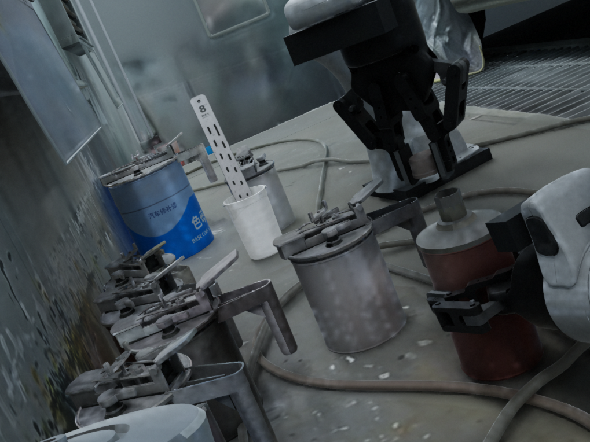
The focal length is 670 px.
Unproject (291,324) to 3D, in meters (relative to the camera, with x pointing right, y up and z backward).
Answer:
(-0.005, -0.147, -0.954)

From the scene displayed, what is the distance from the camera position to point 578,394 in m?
0.589

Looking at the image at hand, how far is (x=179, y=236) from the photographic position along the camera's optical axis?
4.833 feet

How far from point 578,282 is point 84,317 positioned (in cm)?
62.3

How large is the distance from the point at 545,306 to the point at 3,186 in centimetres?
59.1

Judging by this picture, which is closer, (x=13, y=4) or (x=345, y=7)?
(x=345, y=7)

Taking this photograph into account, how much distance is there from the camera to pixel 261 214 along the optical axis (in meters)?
1.252

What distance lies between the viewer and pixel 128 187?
1.435 metres

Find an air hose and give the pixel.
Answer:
[464,387]

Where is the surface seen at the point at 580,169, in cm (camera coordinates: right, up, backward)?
(21.5, 3.9, -50.5)

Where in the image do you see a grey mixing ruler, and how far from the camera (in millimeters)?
[212, 126], 1341 millimeters

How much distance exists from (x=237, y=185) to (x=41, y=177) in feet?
1.361

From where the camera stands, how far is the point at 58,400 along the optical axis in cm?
62.7

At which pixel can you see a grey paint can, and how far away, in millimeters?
[325,268], 772 millimeters

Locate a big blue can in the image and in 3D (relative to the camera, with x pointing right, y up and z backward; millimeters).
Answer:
[138, 192], at (-336, 61, -1436)

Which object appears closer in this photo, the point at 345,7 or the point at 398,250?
the point at 345,7

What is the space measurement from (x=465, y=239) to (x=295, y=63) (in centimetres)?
22.0

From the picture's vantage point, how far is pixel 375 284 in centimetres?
78.9

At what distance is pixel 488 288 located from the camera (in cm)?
58.4

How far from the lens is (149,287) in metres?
0.843

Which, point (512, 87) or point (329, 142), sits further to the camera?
point (329, 142)
